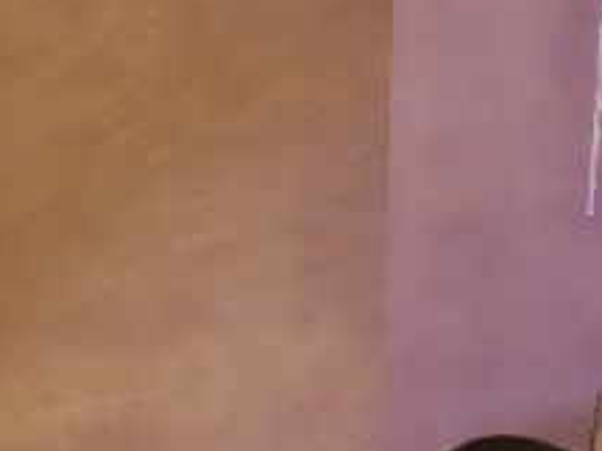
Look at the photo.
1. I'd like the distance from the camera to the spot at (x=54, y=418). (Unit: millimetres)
349 millimetres.
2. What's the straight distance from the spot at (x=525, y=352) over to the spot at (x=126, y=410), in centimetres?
14.0 centimetres.
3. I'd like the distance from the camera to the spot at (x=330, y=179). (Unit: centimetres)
31.4 centimetres.
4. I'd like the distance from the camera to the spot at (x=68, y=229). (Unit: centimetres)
36.3 centimetres.
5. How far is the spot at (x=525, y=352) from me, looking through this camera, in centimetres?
21.5 centimetres.
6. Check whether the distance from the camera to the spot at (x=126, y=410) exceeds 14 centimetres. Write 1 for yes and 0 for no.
1
